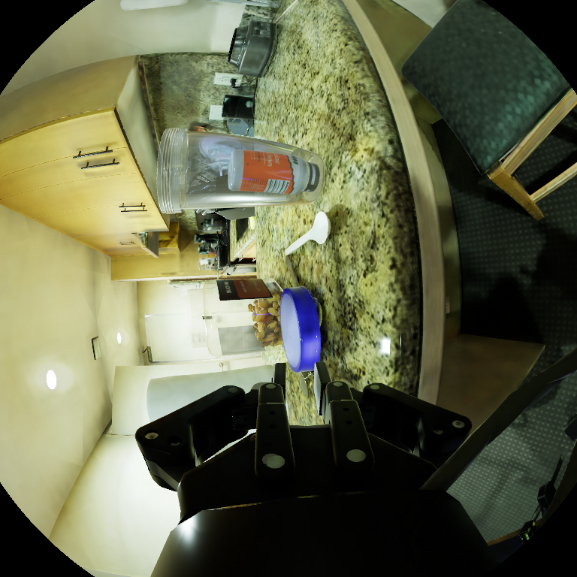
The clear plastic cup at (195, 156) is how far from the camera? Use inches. 7.7 inches
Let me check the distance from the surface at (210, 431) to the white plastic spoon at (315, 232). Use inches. 9.9 inches
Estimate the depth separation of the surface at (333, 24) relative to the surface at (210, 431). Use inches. 3.7 inches
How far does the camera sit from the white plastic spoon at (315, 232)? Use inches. 11.4 inches
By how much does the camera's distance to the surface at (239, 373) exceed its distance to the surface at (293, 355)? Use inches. 7.5 inches
